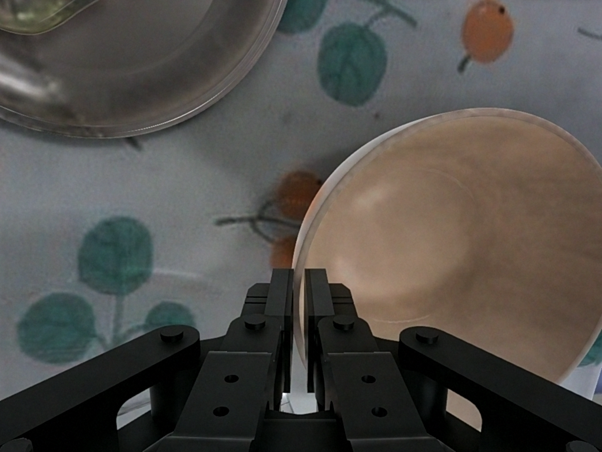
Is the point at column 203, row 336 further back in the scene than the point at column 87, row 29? Yes.
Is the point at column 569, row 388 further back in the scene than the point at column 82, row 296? Yes.
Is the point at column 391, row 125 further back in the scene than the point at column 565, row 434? Yes.
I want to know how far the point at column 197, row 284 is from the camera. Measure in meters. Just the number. 0.216
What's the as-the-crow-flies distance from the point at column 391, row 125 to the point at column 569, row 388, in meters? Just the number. 0.190
